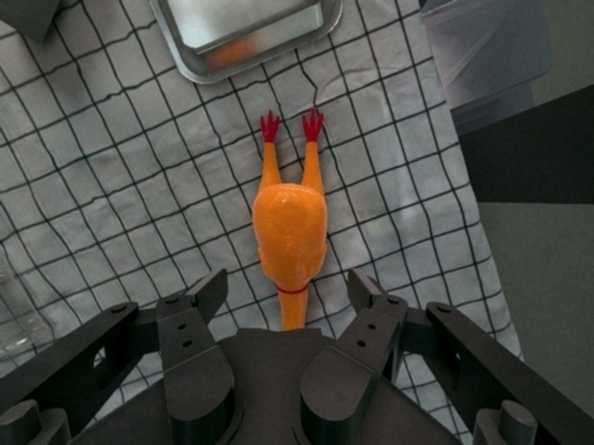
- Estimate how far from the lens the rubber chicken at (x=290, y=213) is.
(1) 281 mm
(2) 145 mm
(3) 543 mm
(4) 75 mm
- (2) 145 mm
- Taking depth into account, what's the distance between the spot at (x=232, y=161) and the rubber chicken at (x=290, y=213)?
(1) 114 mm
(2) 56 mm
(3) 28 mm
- (1) 114 mm
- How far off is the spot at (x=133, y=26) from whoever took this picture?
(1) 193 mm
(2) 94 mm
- (1) 193 mm
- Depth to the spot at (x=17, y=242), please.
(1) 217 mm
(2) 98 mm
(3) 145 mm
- (1) 217 mm
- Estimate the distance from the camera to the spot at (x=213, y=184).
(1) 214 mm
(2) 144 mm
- (1) 214 mm
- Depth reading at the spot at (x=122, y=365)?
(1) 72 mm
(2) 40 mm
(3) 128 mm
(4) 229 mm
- (1) 72 mm
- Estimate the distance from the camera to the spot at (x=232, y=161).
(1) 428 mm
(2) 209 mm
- (2) 209 mm
